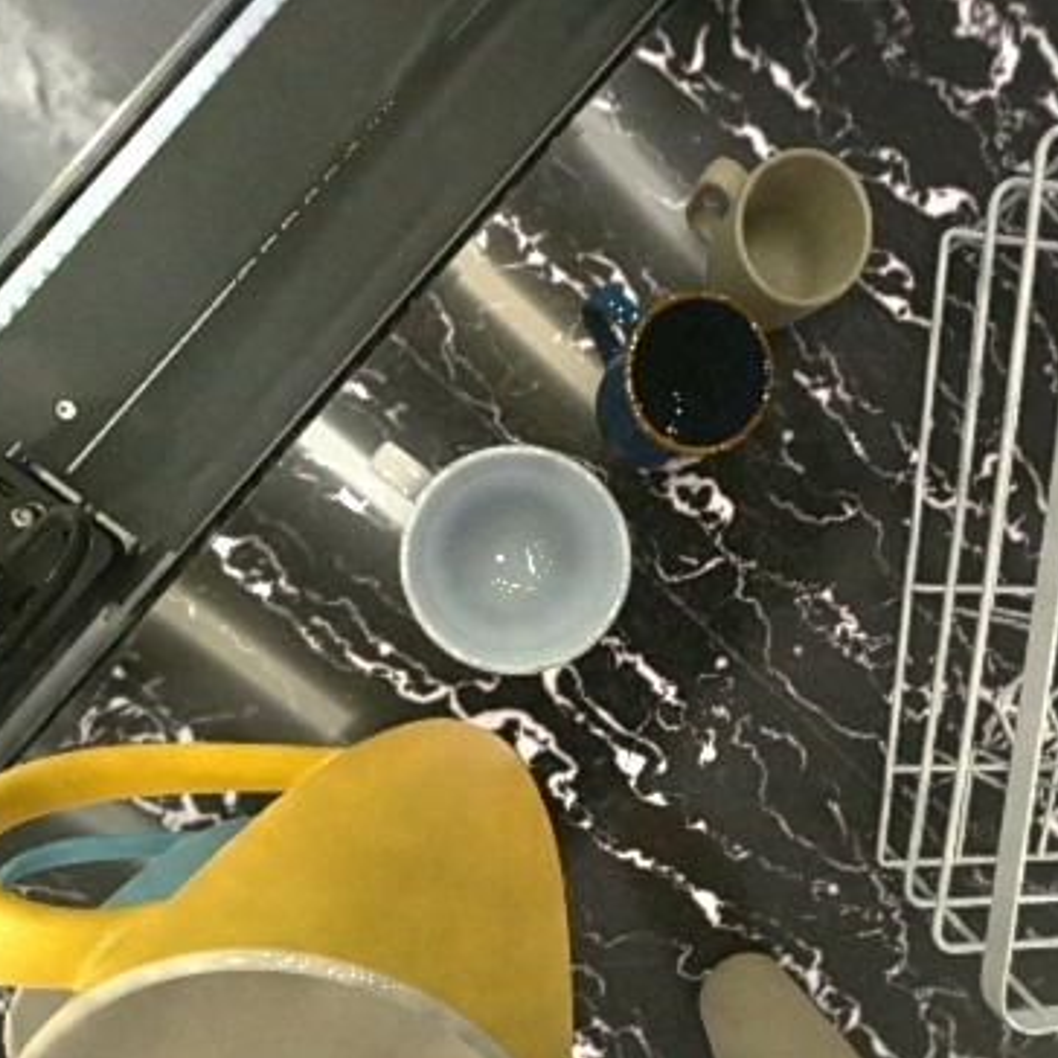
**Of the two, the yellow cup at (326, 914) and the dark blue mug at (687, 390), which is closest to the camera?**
yellow cup

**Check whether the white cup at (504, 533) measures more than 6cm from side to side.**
Yes

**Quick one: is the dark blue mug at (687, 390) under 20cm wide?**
Yes

